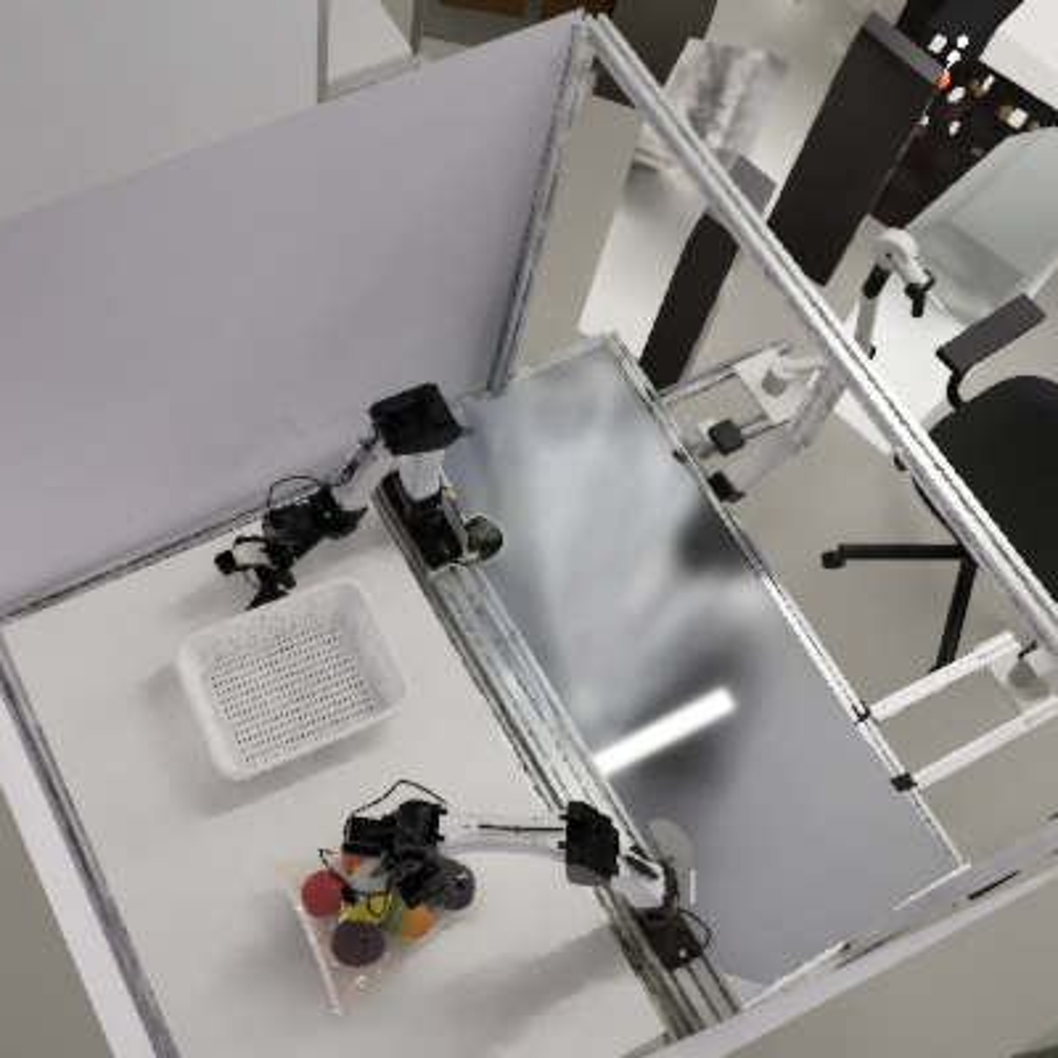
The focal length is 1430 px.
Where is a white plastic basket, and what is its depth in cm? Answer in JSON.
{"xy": [342, 617], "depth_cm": 253.4}
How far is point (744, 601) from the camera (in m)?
2.621
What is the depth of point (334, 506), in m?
2.401
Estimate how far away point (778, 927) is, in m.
2.364
